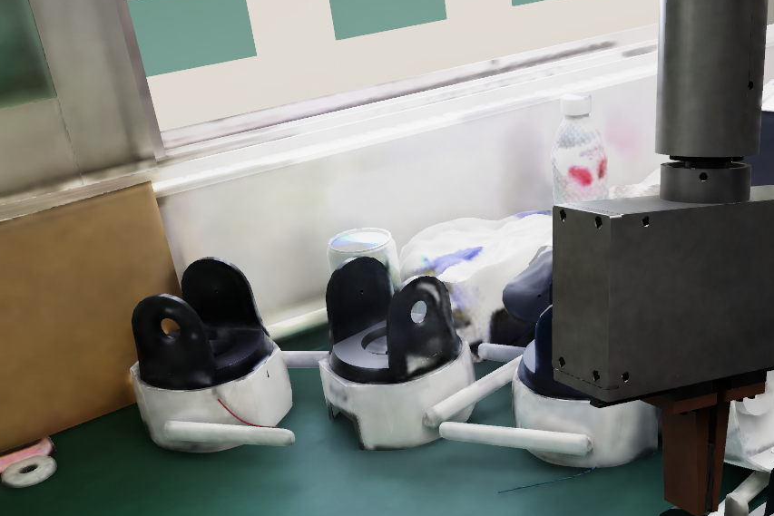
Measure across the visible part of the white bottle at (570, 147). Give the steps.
True span ≈ 5.6 cm
Opposite edges: (551, 149), (606, 145)
Span in the image = √((606 - 551)² + (149 - 145)²) = 55 px
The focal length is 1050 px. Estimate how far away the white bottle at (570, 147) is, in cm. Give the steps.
Distance = focal length · true span / span in the image = 1050 · 5.6 / 55 = 106.9 cm
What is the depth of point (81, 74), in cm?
89.1
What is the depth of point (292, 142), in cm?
101.7
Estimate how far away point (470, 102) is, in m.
1.110
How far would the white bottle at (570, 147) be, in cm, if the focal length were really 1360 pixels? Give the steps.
Distance = focal length · true span / span in the image = 1360 · 5.6 / 55 = 138.5 cm
